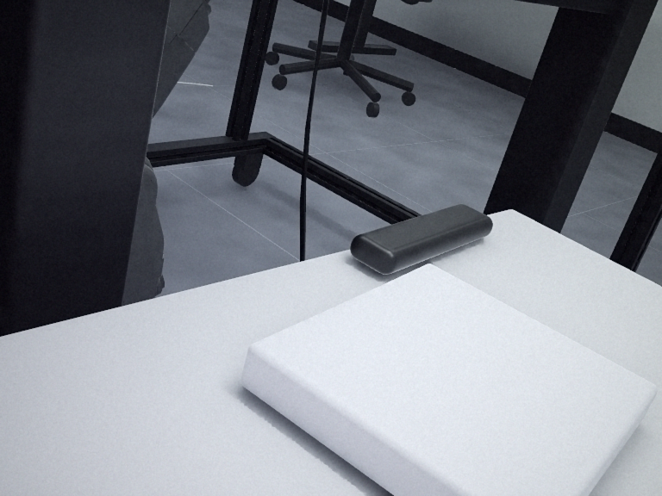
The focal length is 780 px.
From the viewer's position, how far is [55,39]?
19.0 centimetres

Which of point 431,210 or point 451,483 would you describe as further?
point 431,210

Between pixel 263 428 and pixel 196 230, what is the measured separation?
1.550 meters

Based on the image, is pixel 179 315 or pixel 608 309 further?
pixel 608 309

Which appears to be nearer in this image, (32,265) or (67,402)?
(67,402)

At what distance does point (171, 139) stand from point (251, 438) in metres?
2.065

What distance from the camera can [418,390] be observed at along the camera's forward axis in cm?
17.7

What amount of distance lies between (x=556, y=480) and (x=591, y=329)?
10.8 centimetres

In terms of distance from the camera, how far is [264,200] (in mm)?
1938

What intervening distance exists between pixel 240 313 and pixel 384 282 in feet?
0.191

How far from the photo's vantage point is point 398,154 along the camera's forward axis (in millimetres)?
2568

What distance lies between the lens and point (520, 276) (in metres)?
0.282

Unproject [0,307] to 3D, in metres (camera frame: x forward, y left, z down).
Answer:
(0.220, 0.094, 0.017)

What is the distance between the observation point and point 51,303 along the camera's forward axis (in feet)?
0.746

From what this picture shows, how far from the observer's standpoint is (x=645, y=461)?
0.197 m

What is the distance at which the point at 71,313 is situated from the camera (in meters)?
0.235

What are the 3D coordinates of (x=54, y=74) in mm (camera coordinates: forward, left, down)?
(194, 69, -43)
